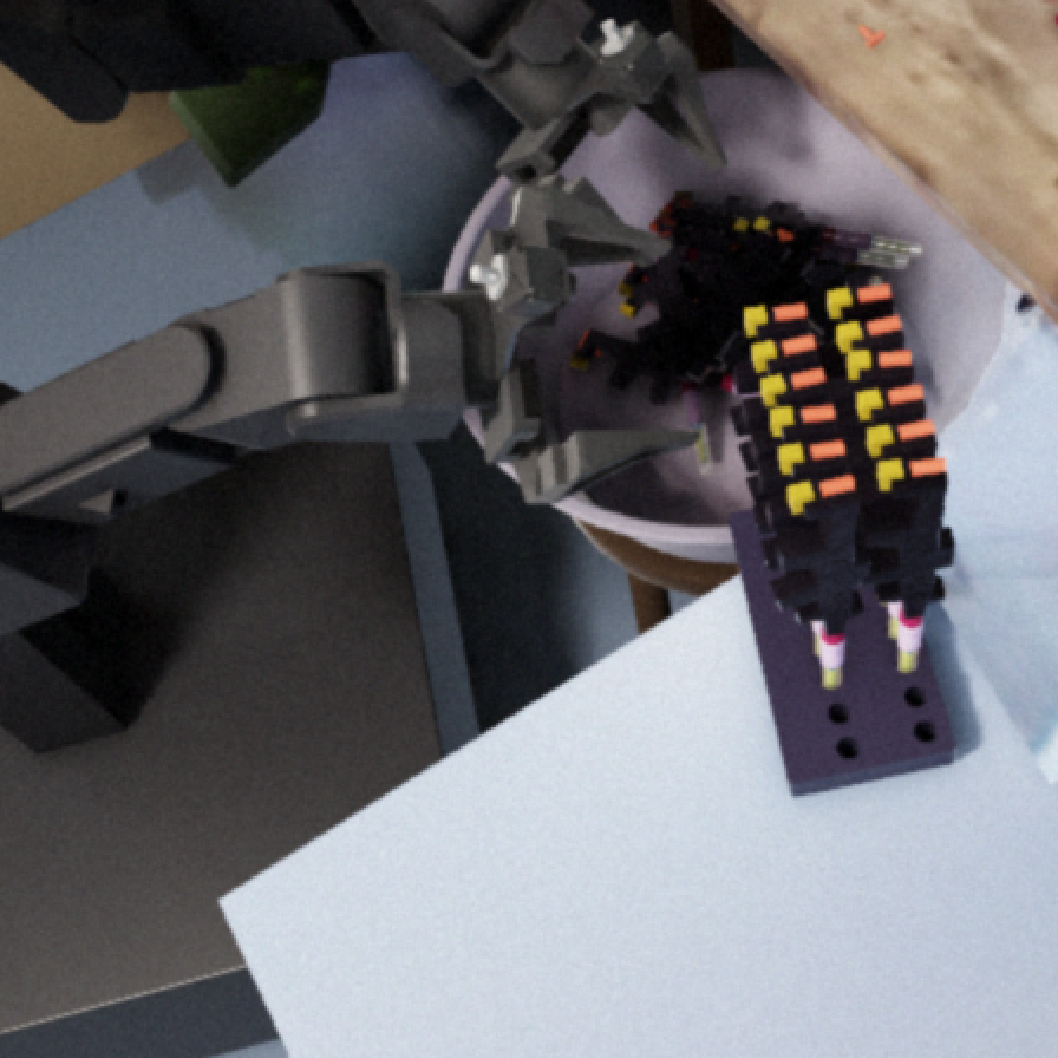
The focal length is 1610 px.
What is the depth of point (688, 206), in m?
1.06
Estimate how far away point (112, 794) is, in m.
1.35
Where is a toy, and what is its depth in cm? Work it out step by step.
Location: (794, 223)
Endpoints: (670, 200), (922, 249)
Size in pixels = √((922 - 670)² + (249 - 200)²) = 257 px
True size ≈ 17.0 cm
Distance from the camera = focal length · true size / size in pixels = 1610 · 17.0 / 257 = 106.5 cm
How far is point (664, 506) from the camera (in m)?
1.01
